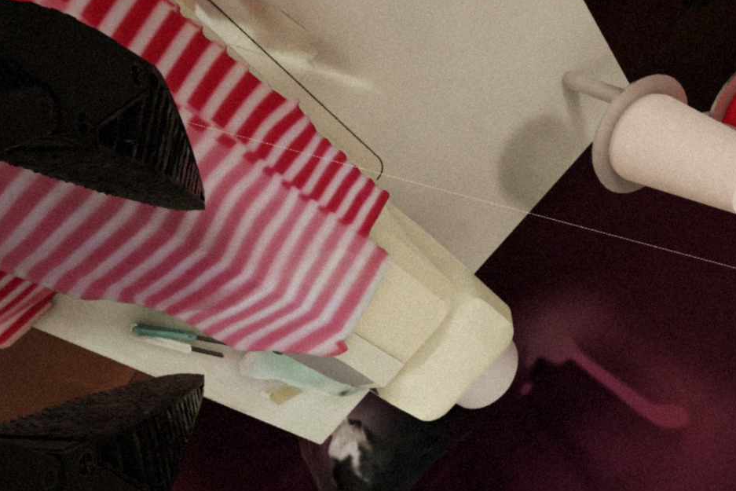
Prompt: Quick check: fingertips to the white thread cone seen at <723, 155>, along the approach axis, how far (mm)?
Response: Moving straight along its axis, the tool tip reaches the level of the white thread cone seen at <723, 155> after 228 millimetres.

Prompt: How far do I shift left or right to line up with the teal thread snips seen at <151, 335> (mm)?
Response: The lateral offset of the teal thread snips seen at <151, 335> from the gripper fingertips is 213 millimetres left.

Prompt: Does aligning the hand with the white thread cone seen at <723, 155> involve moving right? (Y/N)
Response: Y

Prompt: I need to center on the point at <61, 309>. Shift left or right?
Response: From the hand's current position, the point at <61, 309> is to the left.

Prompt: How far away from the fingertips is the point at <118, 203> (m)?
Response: The point at <118, 203> is located 0.099 metres from the end effector's fingertips.

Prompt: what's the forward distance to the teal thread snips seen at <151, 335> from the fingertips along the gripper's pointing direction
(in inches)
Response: The axial distance from the jaws to the teal thread snips seen at <151, 335> is 13.8 inches.

